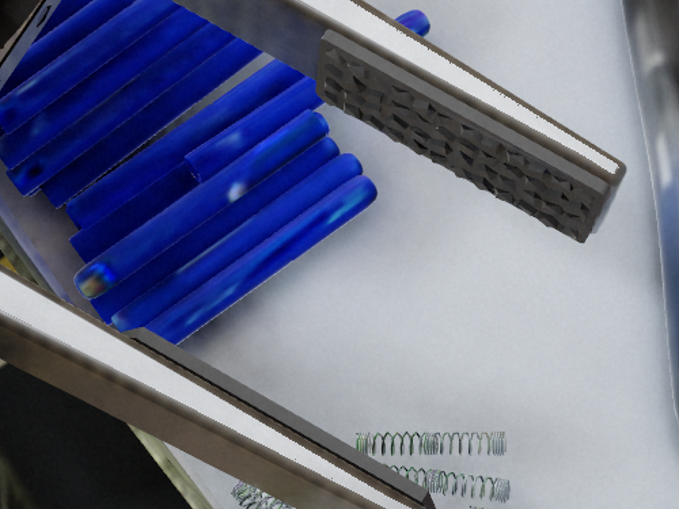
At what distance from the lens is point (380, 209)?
46.8 cm

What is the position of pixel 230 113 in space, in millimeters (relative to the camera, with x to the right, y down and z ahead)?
(-22, -28, 475)

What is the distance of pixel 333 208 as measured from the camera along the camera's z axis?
463 millimetres

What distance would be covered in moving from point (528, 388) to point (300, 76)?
0.082 meters

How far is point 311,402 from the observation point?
1.483 feet

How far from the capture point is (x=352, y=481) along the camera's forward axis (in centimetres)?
34.5

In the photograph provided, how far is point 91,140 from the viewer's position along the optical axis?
1.584ft

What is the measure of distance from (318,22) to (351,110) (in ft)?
0.071

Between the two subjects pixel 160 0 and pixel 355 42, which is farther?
pixel 160 0

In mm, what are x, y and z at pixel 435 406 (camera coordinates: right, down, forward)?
(18, 28, 444)

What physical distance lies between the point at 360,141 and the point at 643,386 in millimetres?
81

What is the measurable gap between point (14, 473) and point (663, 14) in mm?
152

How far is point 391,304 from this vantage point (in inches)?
18.00

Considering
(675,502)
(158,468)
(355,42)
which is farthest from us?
(158,468)

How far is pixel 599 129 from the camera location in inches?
18.23

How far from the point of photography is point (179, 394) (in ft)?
1.142

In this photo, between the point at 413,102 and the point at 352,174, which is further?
the point at 352,174

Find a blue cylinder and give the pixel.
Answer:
(126,261)
